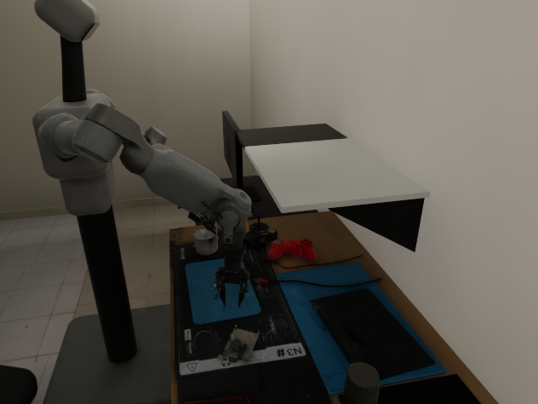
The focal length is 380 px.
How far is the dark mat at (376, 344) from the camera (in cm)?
106.0
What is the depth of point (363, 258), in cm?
135.5
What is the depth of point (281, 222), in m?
1.615
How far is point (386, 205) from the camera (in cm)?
105.6
